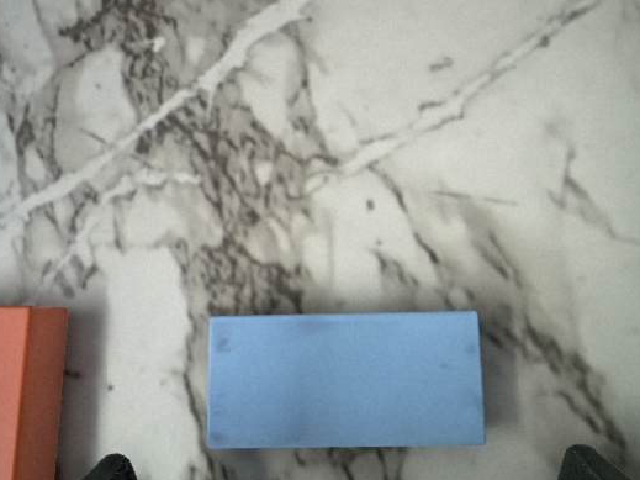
lens-to-light blue block at 406,395 distance	104 millimeters
the light blue block at 406,395 to the spot at pixel 487,281 dist	37 millimeters
3D dist the spot at pixel 192,79 to the spot at pixel 291,24	31 millimeters
